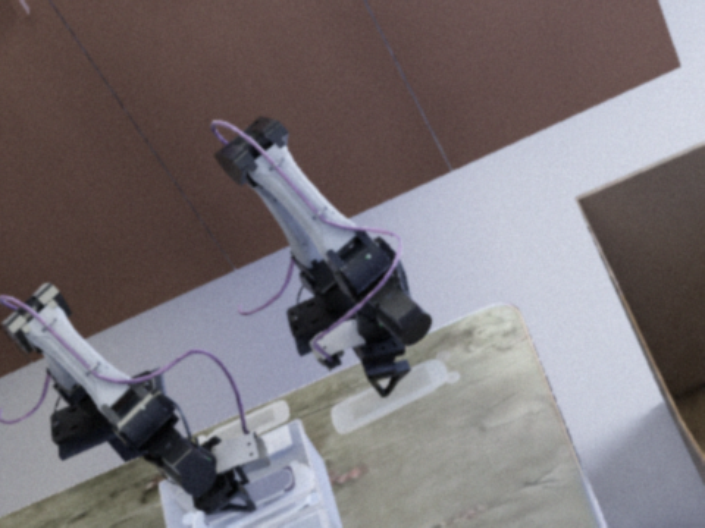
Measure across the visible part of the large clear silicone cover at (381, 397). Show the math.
Physical span ≈ 20.1 cm
Endpoints: (332, 421), (446, 367)
Span in the image = √((446 − 332)² + (421 − 367)²) = 126 px
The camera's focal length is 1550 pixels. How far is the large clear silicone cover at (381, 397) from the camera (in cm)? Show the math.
Depth = focal length × physical span / span in the image = 1550 × 20.1 / 126 = 247.3 cm
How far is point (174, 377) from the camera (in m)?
3.798
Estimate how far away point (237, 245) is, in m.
3.897
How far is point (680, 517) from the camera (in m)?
2.940
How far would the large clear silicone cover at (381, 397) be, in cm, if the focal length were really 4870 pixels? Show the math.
Depth = focal length × physical span / span in the image = 4870 × 20.1 / 126 = 776.9 cm
